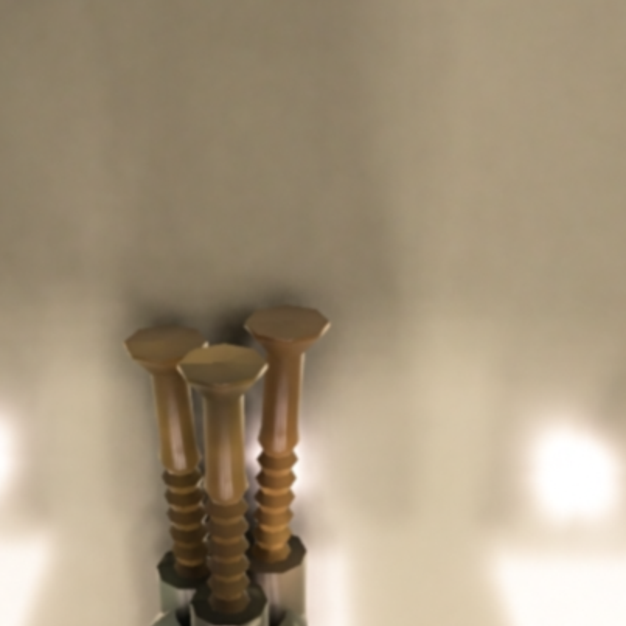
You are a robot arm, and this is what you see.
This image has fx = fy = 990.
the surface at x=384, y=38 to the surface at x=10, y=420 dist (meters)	0.053
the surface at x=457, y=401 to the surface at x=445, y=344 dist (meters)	0.007
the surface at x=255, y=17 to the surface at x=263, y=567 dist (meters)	0.053
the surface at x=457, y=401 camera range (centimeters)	10.1
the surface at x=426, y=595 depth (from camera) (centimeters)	11.1
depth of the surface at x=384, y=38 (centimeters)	8.6
